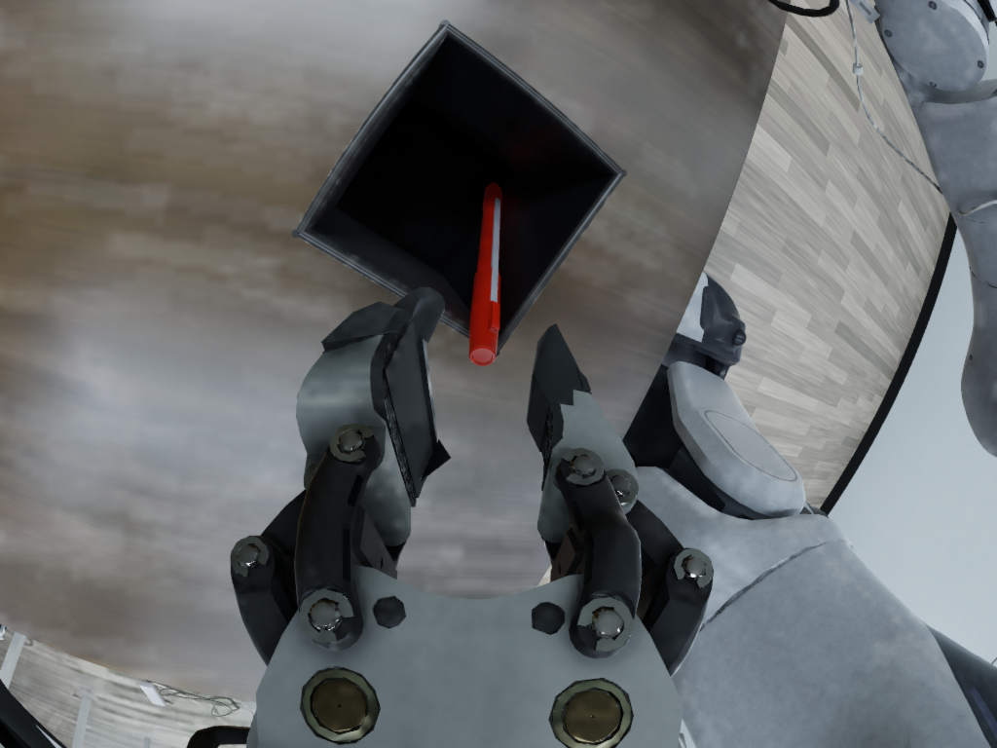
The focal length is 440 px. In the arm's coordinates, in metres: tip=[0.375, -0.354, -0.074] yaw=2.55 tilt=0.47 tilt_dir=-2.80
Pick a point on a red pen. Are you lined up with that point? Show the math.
Red pen: at (491, 277)
Spot straight below the gripper: (473, 324)
Offset right in the image ≈ 0.013 m
Offset up in the image ≈ 0.011 m
Image right, in the arm's axes = (cos(yaw), sin(yaw)) = (cos(2.55), sin(2.55)) = (-0.830, 0.558)
Image up, in the arm's axes = (-sin(yaw), cos(yaw)) = (-0.558, -0.830)
Move = offset right × image right + offset up × image up = 0.013 × (-0.830, 0.558) + 0.011 × (-0.558, -0.830) = (-0.017, -0.002) m
New position = tip + move = (0.375, -0.354) + (-0.017, -0.002) = (0.358, -0.356) m
Length of the move = √((-0.017)² + (-0.002)²) = 0.017 m
Lined up (within 0.02 m)? 0.017 < 0.02, so yes
